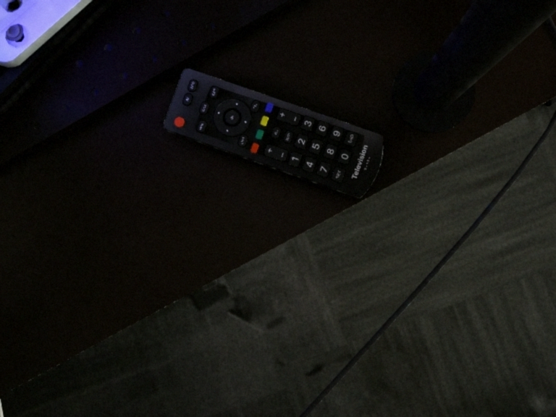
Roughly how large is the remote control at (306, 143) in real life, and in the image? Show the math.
Real size ≈ 16.1 cm
Edges: (173, 97), (378, 169)
Apparent size = √((378 - 173)² + (169 - 97)²) = 217 px
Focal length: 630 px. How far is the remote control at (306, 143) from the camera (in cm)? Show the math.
Distance = focal length × real size / apparent size = 630 × 16.1 / 217 = 46.7 cm
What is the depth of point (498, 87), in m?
0.488
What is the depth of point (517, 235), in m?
1.269
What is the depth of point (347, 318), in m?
1.273
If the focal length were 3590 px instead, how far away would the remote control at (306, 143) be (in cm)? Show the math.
Distance = focal length × real size / apparent size = 3590 × 16.1 / 217 = 266.4 cm
